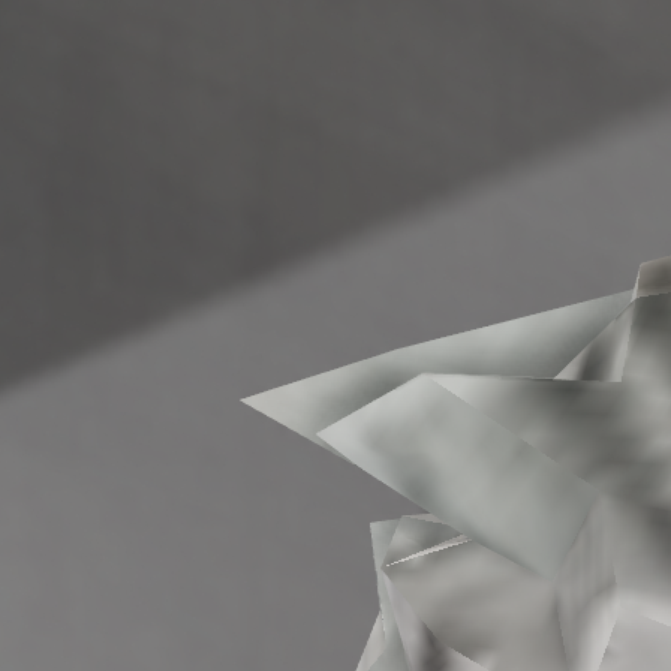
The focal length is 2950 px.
* **more distant of point column 211, row 222 / point column 387, row 441:** Point column 211, row 222
* **point column 533, row 29 z distance from camera:** 719 mm
* **point column 361, row 397 depth estimate:** 255 mm
* **point column 147, row 340 depth:** 576 mm
* **point column 387, row 441 to point column 361, row 397 straight line:** 11 mm
* **d(point column 554, row 171, point column 343, row 252):** 80 mm
